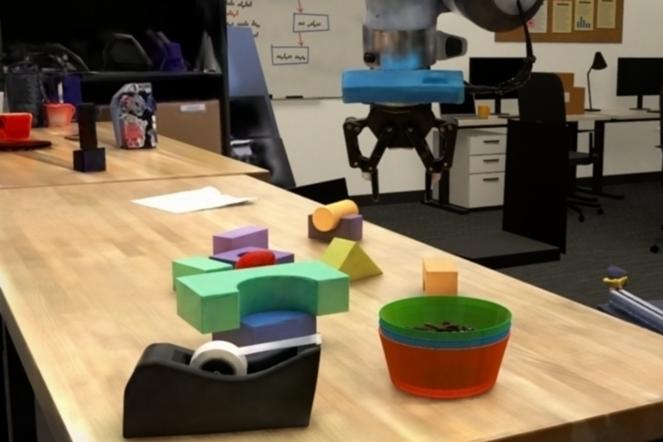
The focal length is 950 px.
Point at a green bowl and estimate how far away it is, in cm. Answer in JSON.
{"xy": [439, 306], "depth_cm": 91.0}
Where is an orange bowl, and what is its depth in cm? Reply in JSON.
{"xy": [422, 378], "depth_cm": 81.5}
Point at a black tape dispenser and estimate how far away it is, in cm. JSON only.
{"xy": [173, 378], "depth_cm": 72.7}
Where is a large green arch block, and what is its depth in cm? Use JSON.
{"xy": [329, 285], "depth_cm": 93.0}
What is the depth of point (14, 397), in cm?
201.4
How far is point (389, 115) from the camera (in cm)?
115.4
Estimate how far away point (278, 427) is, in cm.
75.1
